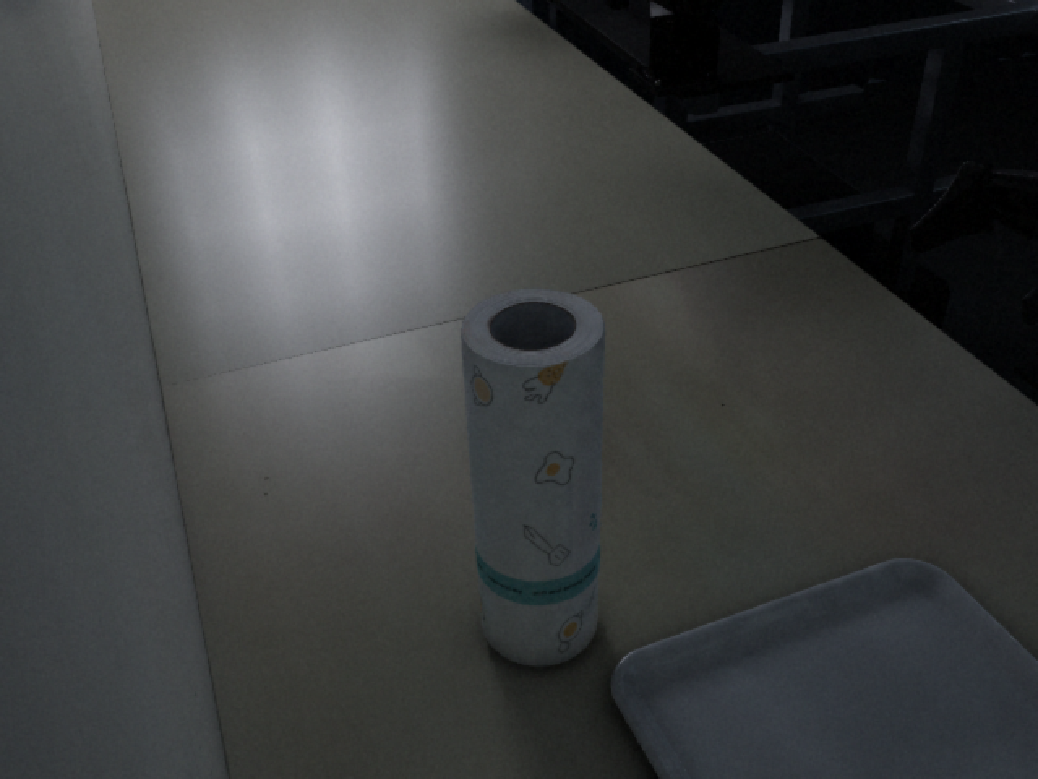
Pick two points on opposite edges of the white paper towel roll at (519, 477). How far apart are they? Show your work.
Physical size ≈ 7.9 cm
Edge pixels: (470, 477), (601, 477)
Size in the image = 601 - 470 = 131 px
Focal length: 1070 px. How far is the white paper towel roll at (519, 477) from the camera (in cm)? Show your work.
Depth = focal length * physical size / size in the image = 1070 * 7.9 / 131 = 64.5 cm
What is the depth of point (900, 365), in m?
0.971
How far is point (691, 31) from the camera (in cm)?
142.5
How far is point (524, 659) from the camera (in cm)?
70.6
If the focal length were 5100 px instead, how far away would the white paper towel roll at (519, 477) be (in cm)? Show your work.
Depth = focal length * physical size / size in the image = 5100 * 7.9 / 131 = 307.6 cm
